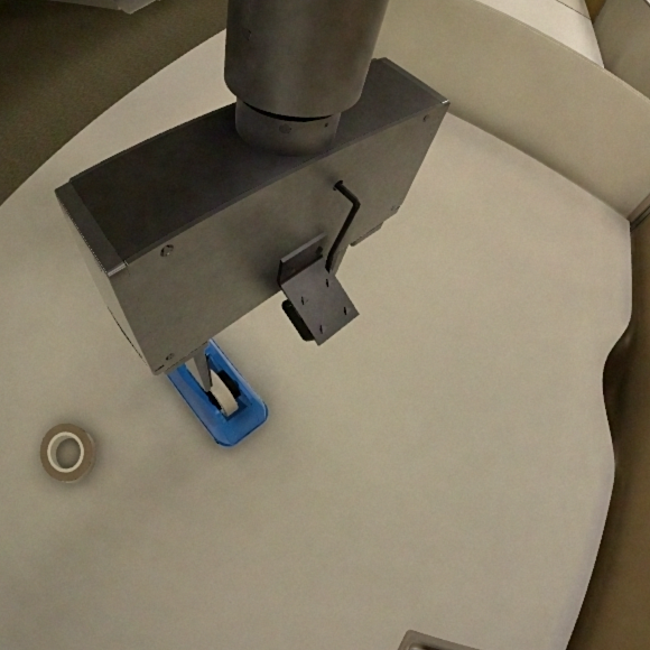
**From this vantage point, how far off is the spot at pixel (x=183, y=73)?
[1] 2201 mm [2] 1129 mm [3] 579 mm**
[3]

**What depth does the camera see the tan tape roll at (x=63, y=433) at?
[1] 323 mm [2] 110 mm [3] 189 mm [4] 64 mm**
[1]

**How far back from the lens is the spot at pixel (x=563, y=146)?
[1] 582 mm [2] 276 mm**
[1]

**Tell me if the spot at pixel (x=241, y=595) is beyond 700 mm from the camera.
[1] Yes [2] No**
[2]

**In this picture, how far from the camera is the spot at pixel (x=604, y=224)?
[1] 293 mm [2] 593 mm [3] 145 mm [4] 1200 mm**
[2]

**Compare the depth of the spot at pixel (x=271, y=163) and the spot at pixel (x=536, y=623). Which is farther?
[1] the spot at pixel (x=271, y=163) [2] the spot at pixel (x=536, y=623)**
[2]

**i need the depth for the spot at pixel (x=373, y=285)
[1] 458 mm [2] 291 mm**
[1]

